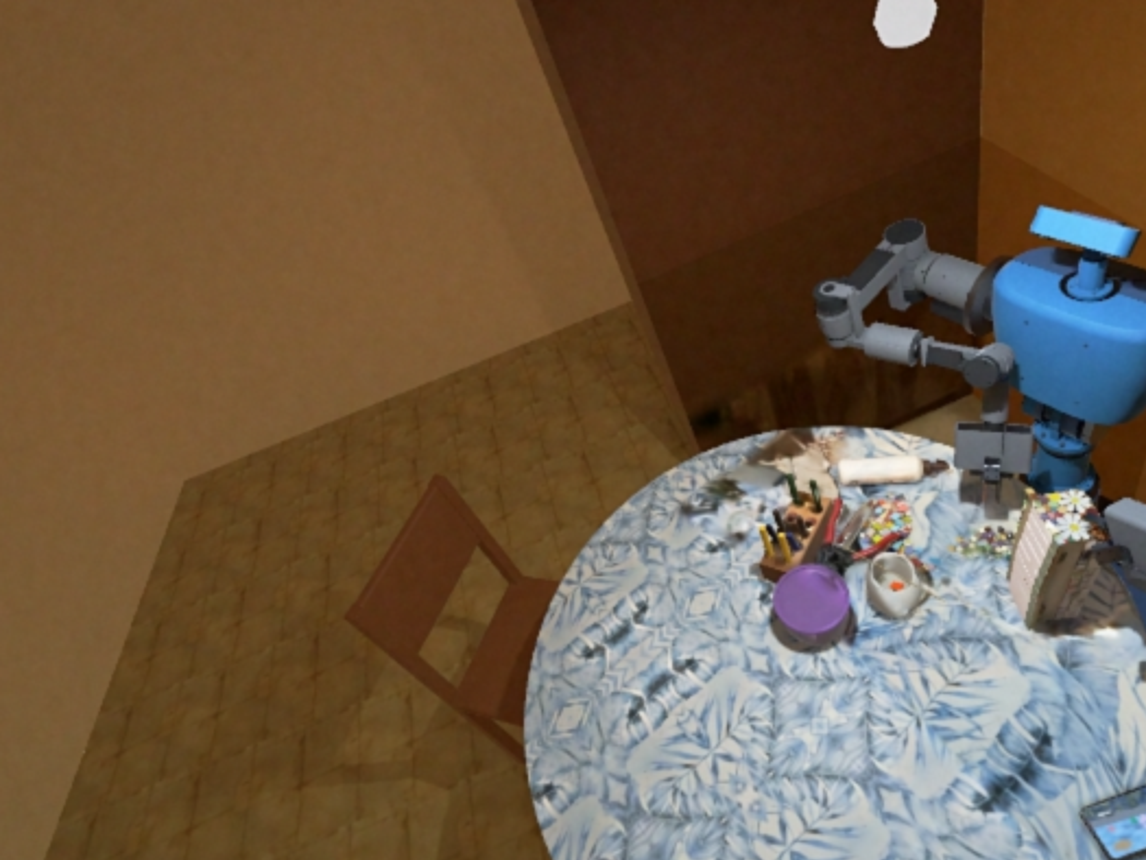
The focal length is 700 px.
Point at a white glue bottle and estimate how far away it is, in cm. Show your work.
Pixel: (896, 472)
Edge pixels: (838, 471), (923, 467)
Apparent span = √((923 - 838)² + (471 - 467)²) = 85 px
Real span ≈ 18.3 cm
Depth = focal length · real span / apparent span = 700 · 18.3 / 85 = 150.7 cm
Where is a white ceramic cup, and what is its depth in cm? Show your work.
Pixel: (887, 596)
Edge pixels: (873, 603), (912, 564)
Apparent span = √((912 - 873)² + (603 - 564)²) = 55 px
Real span ≈ 10.8 cm
Depth = focal length · real span / apparent span = 700 · 10.8 / 55 = 137.5 cm
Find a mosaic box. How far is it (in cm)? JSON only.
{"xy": [1042, 594], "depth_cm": 121.0}
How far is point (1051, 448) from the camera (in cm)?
143.7
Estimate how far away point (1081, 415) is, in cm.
128.4
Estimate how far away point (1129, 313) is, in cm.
113.7
